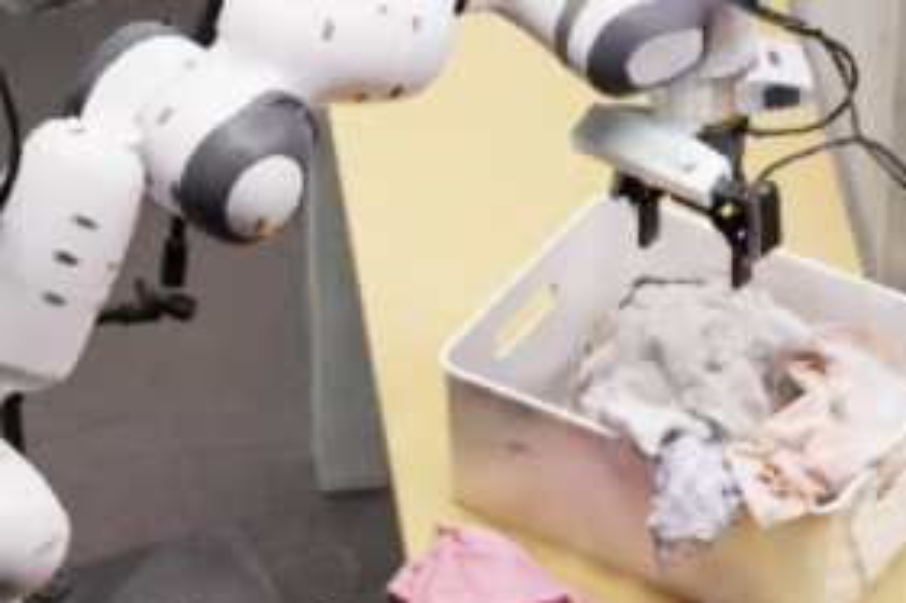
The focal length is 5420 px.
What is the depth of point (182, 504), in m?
5.853
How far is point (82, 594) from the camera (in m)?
4.609
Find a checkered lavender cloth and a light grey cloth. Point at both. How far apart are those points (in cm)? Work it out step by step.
Checkered lavender cloth: pixel (691, 498), depth: about 443.6 cm
Light grey cloth: pixel (701, 375), depth: about 448.4 cm
Difference in the image plane: about 10.3 cm
Depth difference = 448.4 - 443.6 = 4.8 cm
Total distance = sqrt(difference in the image plane^2 + depth difference^2) = sqrt(10.3^2 + 4.8^2) = 11.4 cm
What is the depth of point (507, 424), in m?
4.565
